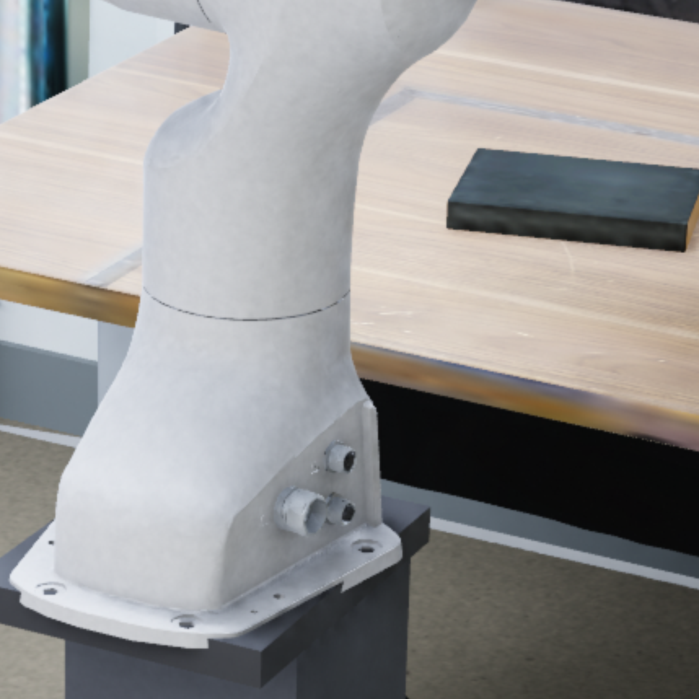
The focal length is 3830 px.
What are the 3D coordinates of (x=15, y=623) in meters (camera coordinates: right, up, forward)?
(-0.173, -0.142, 1.981)

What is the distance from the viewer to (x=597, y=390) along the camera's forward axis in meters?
2.30

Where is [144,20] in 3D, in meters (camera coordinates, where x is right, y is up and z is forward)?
(-0.224, 0.359, 4.182)

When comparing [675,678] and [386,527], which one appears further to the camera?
[675,678]

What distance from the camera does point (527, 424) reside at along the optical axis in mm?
3219

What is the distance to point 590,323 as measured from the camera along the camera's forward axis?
7.872 ft

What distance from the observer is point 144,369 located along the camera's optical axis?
6.541 feet

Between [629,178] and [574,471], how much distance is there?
25.85 inches

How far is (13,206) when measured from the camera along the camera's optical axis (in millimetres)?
2569

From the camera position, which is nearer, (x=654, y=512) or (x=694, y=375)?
(x=694, y=375)

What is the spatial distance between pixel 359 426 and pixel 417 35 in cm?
24.0

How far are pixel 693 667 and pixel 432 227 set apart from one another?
1.43 m

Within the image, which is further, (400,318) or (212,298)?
(400,318)

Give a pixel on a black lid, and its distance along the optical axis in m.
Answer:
(530,180), 2.584 m

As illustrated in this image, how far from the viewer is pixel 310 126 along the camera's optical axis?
6.318 ft

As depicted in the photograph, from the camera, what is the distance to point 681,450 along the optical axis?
10.350ft

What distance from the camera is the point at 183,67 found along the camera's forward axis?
9.386 ft

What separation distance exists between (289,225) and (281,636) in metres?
0.21
